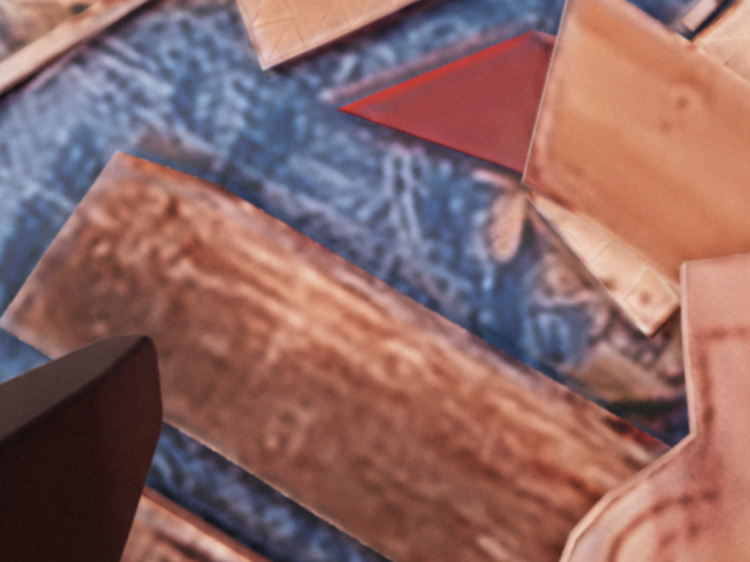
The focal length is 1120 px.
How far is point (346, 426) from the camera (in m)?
0.26
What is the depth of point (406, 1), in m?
0.28
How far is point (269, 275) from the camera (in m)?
0.26
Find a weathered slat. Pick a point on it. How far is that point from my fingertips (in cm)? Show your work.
Where the fingertips would meet: pixel (590, 390), depth ≈ 11.2 cm
Weathered slat: pixel (401, 461), depth ≈ 25.5 cm
Forward = object depth - fingertip depth = 25.5 - 11.2 = 14.3 cm
Right of the fingertips ≈ -3.1 cm
Down from the fingertips ≈ 4.6 cm
Total distance = sqrt(forward^2 + right^2 + down^2) = sqrt(14.3^2 + (-3.1)^2 + 4.6^2) = 15.3 cm
